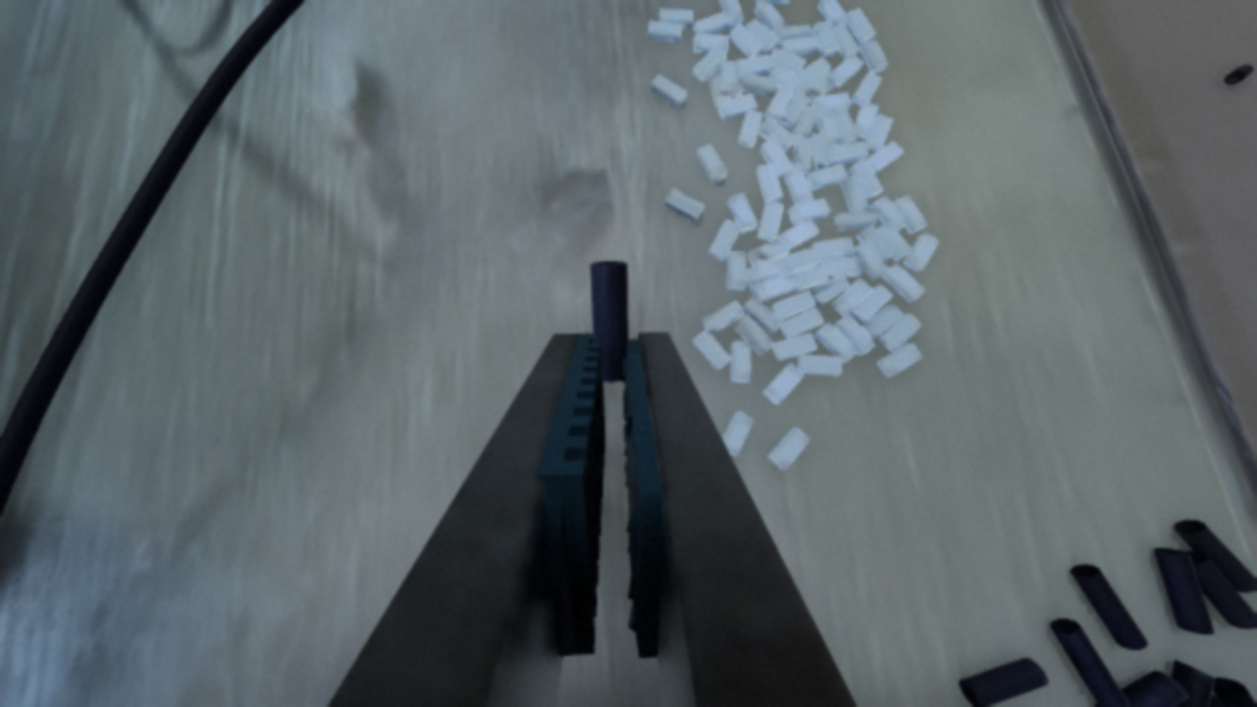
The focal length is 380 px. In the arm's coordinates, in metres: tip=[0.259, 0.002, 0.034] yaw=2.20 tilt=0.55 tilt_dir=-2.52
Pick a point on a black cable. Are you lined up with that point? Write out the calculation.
Black cable: pixel (169, 158)
Going straight down, the gripper lands at: (615, 402)
Offset right in the image: about -0.145 m
Offset up in the image: about 0.083 m
Image right, in the arm's axes = (cos(yaw), sin(yaw)) = (cos(2.20), sin(2.20)) = (-0.589, 0.808)
Image up, in the arm's axes = (-sin(yaw), cos(yaw)) = (-0.808, -0.589)
Move = offset right * image right + offset up * image up = -0.145 * (-0.589, 0.808) + 0.083 * (-0.808, -0.589) = (0.018, -0.166) m
New position = tip + move = (0.259, 0.002) + (0.018, -0.166) = (0.277, -0.164) m
Distance to move = sqrt(0.018^2 + (-0.166)^2) = 0.167 m
Lined up (within 0.02 m)? 0.167 >= 0.02, so no
